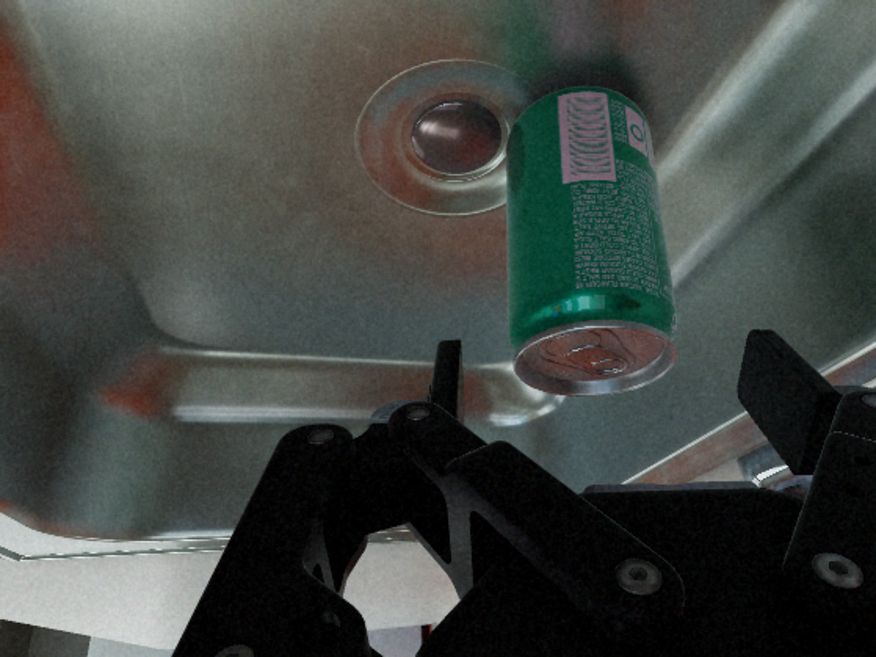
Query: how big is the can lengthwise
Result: approximately 0.111 metres
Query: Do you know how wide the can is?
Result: approximately 0.054 metres
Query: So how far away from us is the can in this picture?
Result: approximately 0.199 metres
